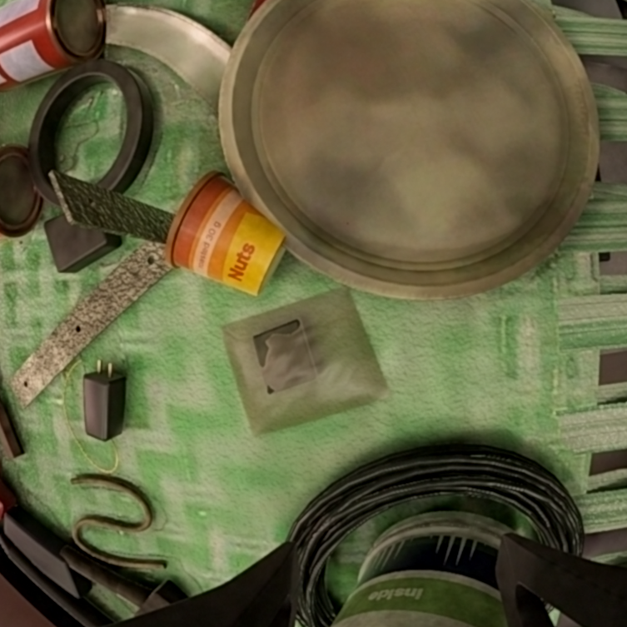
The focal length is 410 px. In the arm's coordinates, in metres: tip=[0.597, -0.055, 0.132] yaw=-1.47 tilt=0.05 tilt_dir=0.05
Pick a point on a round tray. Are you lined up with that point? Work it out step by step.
Round tray: at (481, 126)
Where the gripper would land: (376, 410)
Gap right in the picture: about 0.062 m
Gap up in the picture: about 0.164 m
Picture right, in the arm's axes = (cos(yaw), sin(yaw)) = (cos(-1.47), sin(-1.47)) = (0.101, -0.995)
Picture up, in the arm's axes = (-sin(yaw), cos(yaw)) = (0.995, 0.101)
Move = gap right * picture right + gap up * picture up = 0.062 * (0.101, -0.995) + 0.164 * (0.995, 0.101) = (0.169, -0.045) m
Goal = tip + move = (0.597, -0.055) + (0.169, -0.045) = (0.766, -0.100) m
Length of the move = sqrt(0.169^2 + (-0.045)^2) = 0.175 m
Lined up (within 0.02 m)? 0.175 >= 0.02, so no
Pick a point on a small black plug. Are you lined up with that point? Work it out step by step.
Small black plug: at (99, 415)
Where the gripper would land: (376, 410)
Gap right in the picture: about -0.177 m
Gap up in the picture: about -0.012 m
Picture right, in the arm's axes = (cos(yaw), sin(yaw)) = (cos(-1.47), sin(-1.47)) = (0.101, -0.995)
Picture up, in the arm's axes = (-sin(yaw), cos(yaw)) = (0.995, 0.101)
Move = gap right * picture right + gap up * picture up = -0.177 * (0.101, -0.995) + (-0.012) * (0.995, 0.101) = (-0.030, 0.175) m
Goal = tip + move = (0.597, -0.055) + (-0.030, 0.175) = (0.567, 0.120) m
Length of the move = sqrt((-0.030)^2 + 0.175^2) = 0.178 m
Lined up (within 0.02 m)? 0.178 >= 0.02, so no
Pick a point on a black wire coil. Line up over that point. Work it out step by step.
Black wire coil: at (347, 495)
Where the gripper would land: (376, 410)
Gap right in the picture: about -0.017 m
Gap up in the picture: about -0.046 m
Picture right, in the arm's axes = (cos(yaw), sin(yaw)) = (cos(-1.47), sin(-1.47)) = (0.101, -0.995)
Picture up, in the arm's axes = (-sin(yaw), cos(yaw)) = (0.995, 0.101)
Move = gap right * picture right + gap up * picture up = -0.017 * (0.101, -0.995) + (-0.046) * (0.995, 0.101) = (-0.047, 0.012) m
Goal = tip + move = (0.597, -0.055) + (-0.047, 0.012) = (0.550, -0.043) m
Length of the move = sqrt((-0.047)^2 + 0.012^2) = 0.049 m
Lined up before the move (within 0.02 m)? 0.049 >= 0.02, so no
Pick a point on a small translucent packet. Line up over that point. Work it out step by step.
Small translucent packet: at (283, 387)
Where the gripper would land: (376, 410)
Gap right in the picture: about -0.053 m
Gap up in the picture: about 0.015 m
Picture right, in the arm's axes = (cos(yaw), sin(yaw)) = (cos(-1.47), sin(-1.47)) = (0.101, -0.995)
Picture up, in the arm's axes = (-sin(yaw), cos(yaw)) = (0.995, 0.101)
Move = gap right * picture right + gap up * picture up = -0.053 * (0.101, -0.995) + 0.015 * (0.995, 0.101) = (0.010, 0.054) m
Goal = tip + move = (0.597, -0.055) + (0.010, 0.054) = (0.607, -0.001) m
Length of the move = sqrt(0.010^2 + 0.054^2) = 0.055 m
Lined up before the move (within 0.02 m)? 0.055 >= 0.02, so no
